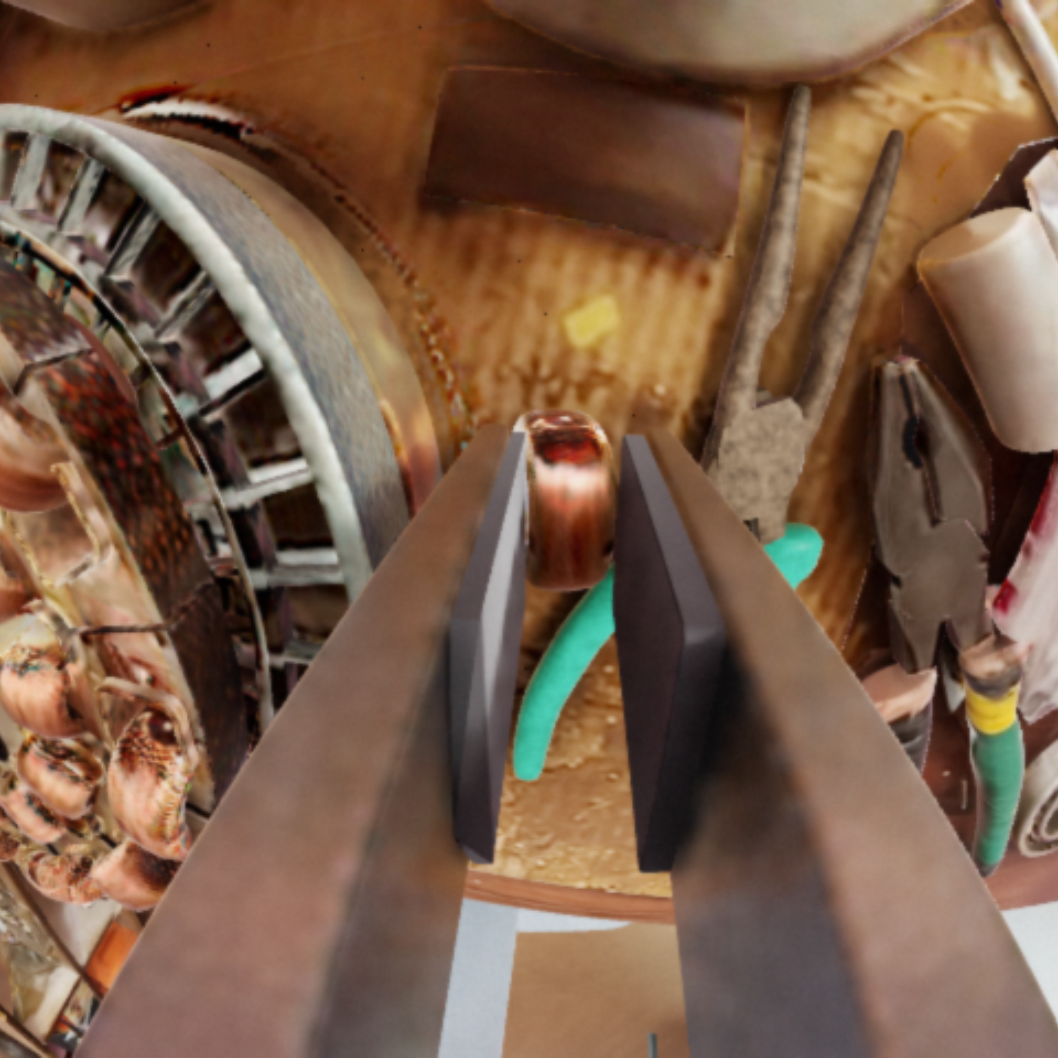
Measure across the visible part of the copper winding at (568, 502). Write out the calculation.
Real size ≈ 2.8 cm
Endpoints: (562, 410), (575, 590)
Size in pixels = √((575 - 562)² + (590 - 410)²) = 180 px
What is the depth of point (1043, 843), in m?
0.160
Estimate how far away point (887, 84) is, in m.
0.088
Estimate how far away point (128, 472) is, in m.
0.065
